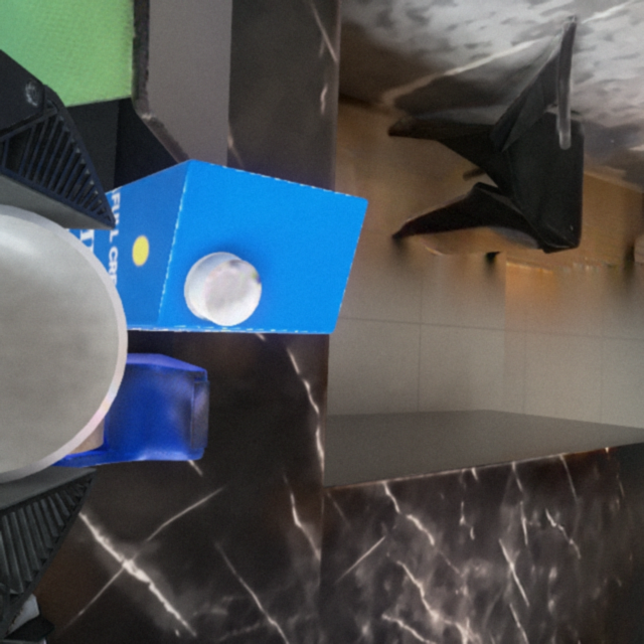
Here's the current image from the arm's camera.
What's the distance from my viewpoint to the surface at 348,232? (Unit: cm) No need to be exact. Its depth is about 30 cm.
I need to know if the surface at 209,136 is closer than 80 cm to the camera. yes
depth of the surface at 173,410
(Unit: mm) Estimated at 388 mm.
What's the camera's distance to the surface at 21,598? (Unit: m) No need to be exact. Roughly 0.15 m from the viewpoint.
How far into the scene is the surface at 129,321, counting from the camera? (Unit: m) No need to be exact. Depth: 0.27 m.
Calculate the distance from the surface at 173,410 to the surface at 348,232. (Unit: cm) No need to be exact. My estimate is 17 cm.
